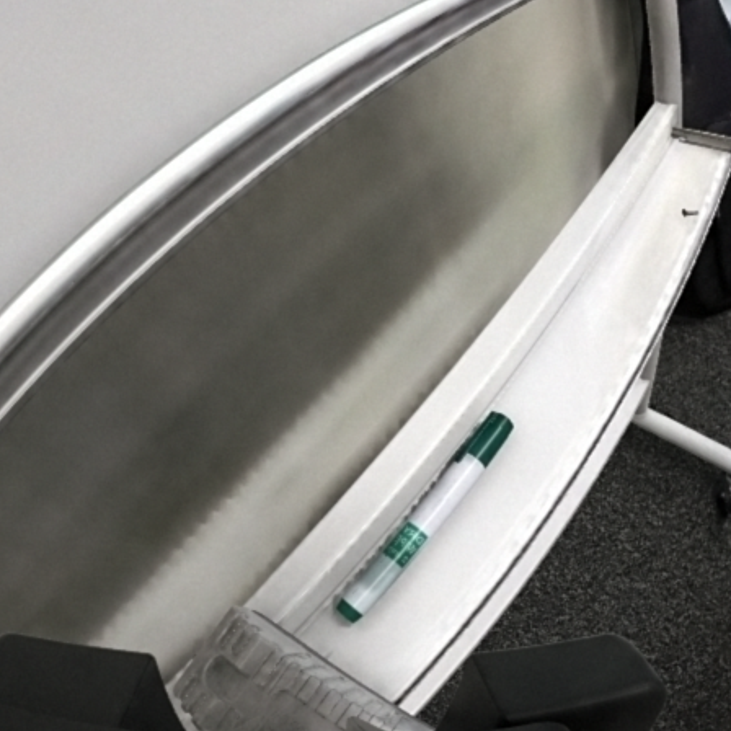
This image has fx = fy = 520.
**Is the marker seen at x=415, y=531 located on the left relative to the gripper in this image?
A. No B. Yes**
A

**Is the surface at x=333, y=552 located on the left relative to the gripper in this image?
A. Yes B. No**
B

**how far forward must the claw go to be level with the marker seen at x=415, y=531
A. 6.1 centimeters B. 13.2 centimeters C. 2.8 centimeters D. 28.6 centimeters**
B

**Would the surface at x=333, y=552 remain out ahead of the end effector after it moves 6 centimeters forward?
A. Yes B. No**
A

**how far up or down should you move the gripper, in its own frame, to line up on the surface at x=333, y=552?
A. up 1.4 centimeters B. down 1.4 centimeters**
B

